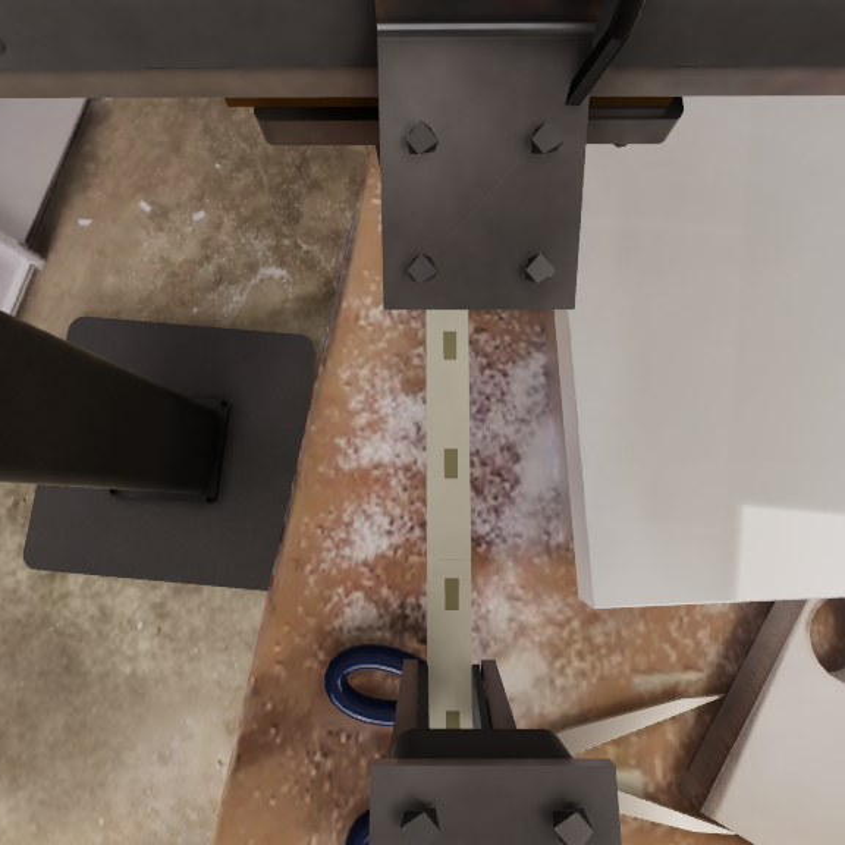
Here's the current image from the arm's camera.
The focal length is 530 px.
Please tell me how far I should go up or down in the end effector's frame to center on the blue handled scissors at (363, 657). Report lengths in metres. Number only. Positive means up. -0.033
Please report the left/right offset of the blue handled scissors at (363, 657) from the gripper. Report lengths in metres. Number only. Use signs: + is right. -0.032
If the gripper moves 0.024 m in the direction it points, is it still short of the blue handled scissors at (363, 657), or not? yep
